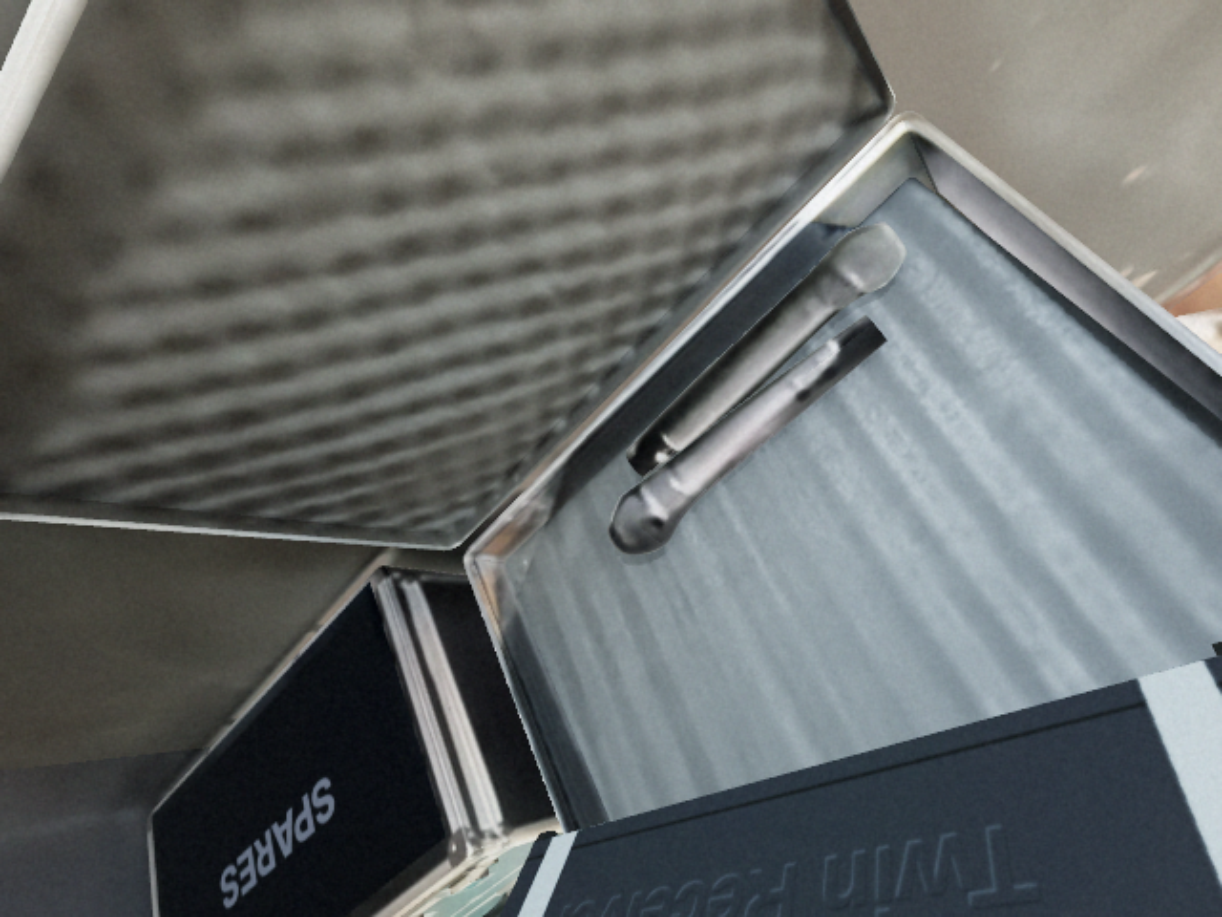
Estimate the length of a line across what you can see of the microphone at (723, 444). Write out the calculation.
Physical size ≈ 26.1 cm
Edge pixels: (614, 545), (866, 315)
Apparent size = √((866 − 614)² + (545 − 315)²) = 341 px
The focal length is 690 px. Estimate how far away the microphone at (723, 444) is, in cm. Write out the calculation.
Distance = focal length × physical size / apparent size = 690 × 26.1 / 341 = 52.8 cm
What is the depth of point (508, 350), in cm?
51.7
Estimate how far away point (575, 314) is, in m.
0.521
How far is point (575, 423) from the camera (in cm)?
60.7
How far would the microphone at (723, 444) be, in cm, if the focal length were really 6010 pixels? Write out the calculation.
Distance = focal length × physical size / apparent size = 6010 × 26.1 / 341 = 460.0 cm
